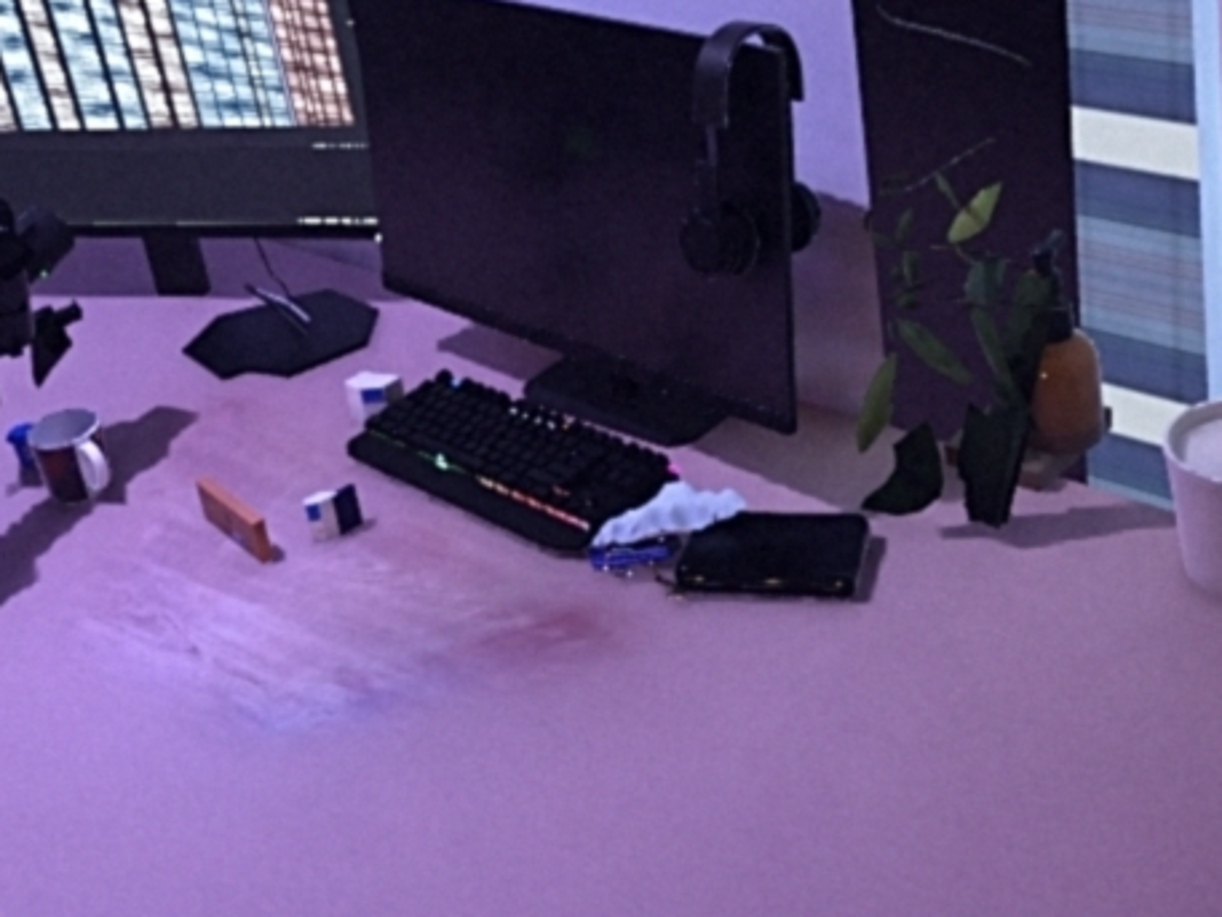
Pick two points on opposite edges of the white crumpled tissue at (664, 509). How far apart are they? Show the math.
True span ≈ 12.2 cm
Edge pixels: (612, 519), (740, 496)
Span in pixels = sqrt((740 - 612)^2 + (519 - 496)^2) = 130 px
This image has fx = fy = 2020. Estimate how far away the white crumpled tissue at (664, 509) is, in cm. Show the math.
Depth = focal length * true span / span in pixels = 2020 * 12.2 / 130 = 189.6 cm
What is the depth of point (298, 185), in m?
2.374
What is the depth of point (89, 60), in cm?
238.2
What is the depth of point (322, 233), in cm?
240.0
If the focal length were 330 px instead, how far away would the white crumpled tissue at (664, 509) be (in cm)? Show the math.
Depth = focal length * true span / span in pixels = 330 * 12.2 / 130 = 31.0 cm
